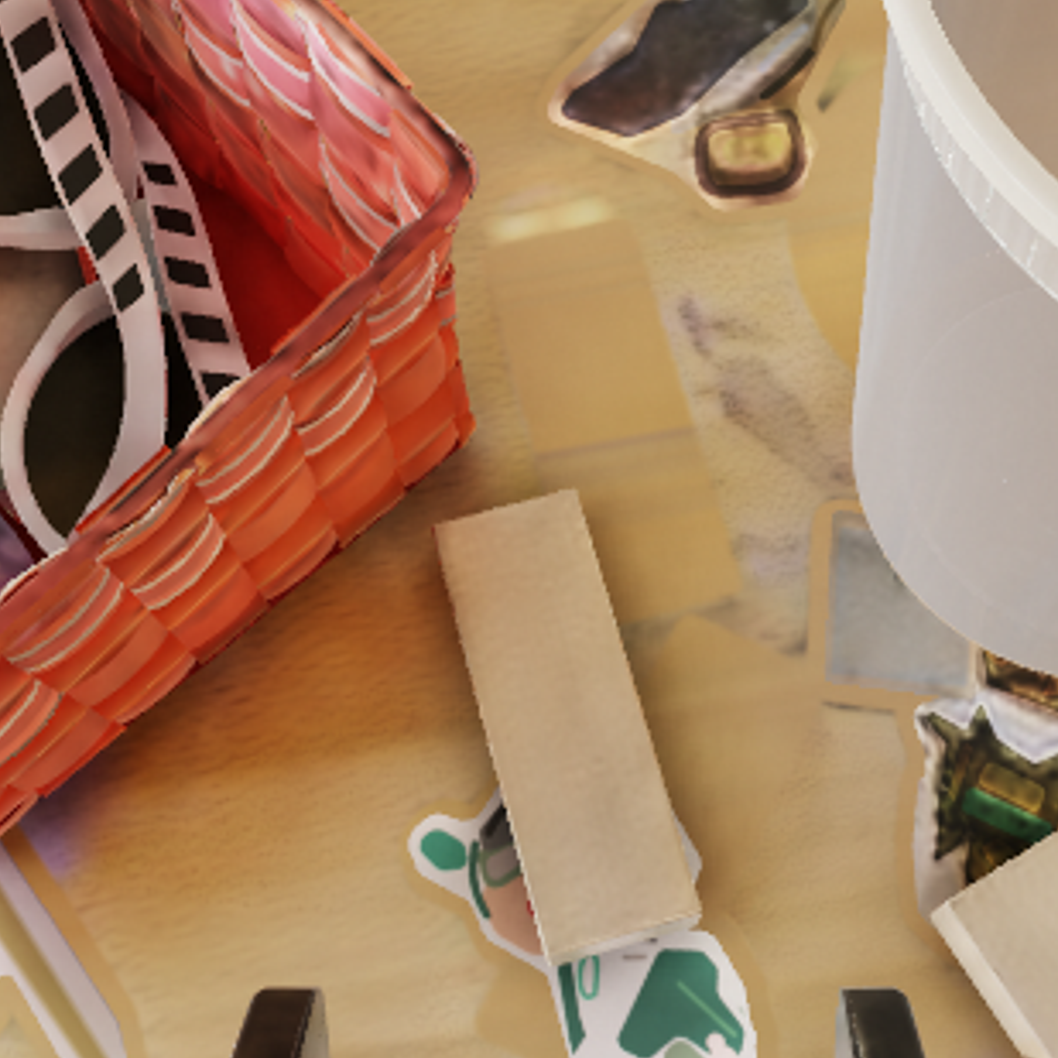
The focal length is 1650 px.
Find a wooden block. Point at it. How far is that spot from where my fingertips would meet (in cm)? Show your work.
Where the fingertips would meet: at (577, 1040), depth ≈ 17.7 cm
Wooden block: at (570, 727), depth ≈ 26.4 cm
Ahead = object depth − fingertip depth = 26.4 − 17.7 = 8.7 cm
Right of the fingertips ≈ -0.2 cm
Down from the fingertips ≈ -2.7 cm
Distance = √(ahead² + right² + down²) = √(8.7² + (-0.2)² + (-2.7)²) = 9.1 cm
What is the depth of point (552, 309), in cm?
30.5
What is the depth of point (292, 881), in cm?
27.1
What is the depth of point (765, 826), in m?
0.273
